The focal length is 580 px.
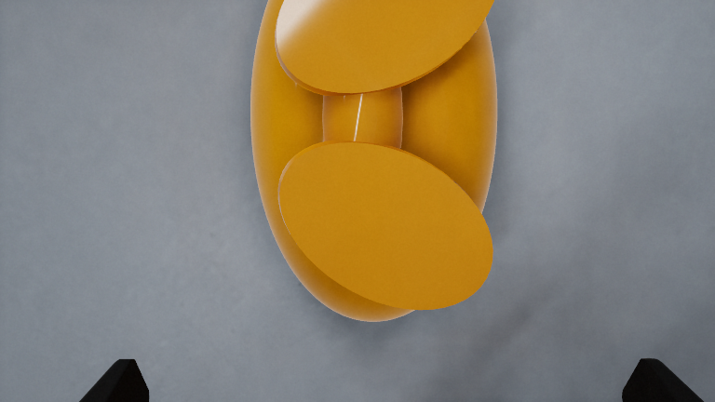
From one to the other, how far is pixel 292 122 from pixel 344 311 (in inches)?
2.37

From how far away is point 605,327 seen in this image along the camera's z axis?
0.211 meters

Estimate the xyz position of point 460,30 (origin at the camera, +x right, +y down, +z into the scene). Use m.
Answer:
(0.023, -0.038, 0.131)

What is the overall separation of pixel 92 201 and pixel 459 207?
13.4 cm

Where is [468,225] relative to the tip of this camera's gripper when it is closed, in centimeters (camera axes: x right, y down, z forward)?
(2.0, -2.9, 1.9)

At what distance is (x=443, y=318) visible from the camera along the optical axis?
0.210m

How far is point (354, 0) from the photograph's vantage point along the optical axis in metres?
0.130

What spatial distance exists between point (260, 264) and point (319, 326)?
0.031m

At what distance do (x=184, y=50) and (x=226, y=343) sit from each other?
104 millimetres

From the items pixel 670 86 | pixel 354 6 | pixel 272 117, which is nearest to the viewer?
pixel 354 6

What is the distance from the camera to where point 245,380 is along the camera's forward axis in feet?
0.697

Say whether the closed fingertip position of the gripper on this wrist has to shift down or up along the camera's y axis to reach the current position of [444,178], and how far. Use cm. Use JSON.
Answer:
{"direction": "up", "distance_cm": 4.0}

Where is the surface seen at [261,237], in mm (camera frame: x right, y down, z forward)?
(-34, 13, 206)

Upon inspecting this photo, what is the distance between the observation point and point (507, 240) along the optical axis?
206mm

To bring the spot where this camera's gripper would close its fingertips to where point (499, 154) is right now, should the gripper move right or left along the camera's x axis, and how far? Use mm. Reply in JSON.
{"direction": "right", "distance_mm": 43}

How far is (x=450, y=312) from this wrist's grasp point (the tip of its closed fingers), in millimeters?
96

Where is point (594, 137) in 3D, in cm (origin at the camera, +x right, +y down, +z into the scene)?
(8.2, -2.2, 20.2)

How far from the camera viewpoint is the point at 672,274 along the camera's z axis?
0.208 metres

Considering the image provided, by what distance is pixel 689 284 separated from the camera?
20.9 centimetres

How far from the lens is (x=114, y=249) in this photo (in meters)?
0.206

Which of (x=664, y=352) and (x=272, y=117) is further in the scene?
(x=664, y=352)

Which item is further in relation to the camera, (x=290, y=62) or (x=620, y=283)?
(x=620, y=283)

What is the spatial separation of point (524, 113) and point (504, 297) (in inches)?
2.58

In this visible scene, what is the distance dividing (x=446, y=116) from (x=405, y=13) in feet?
0.105

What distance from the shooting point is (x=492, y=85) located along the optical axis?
0.164 m

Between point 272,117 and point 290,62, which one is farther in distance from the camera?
point 272,117

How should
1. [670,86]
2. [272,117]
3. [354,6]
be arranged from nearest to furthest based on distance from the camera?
[354,6] < [272,117] < [670,86]
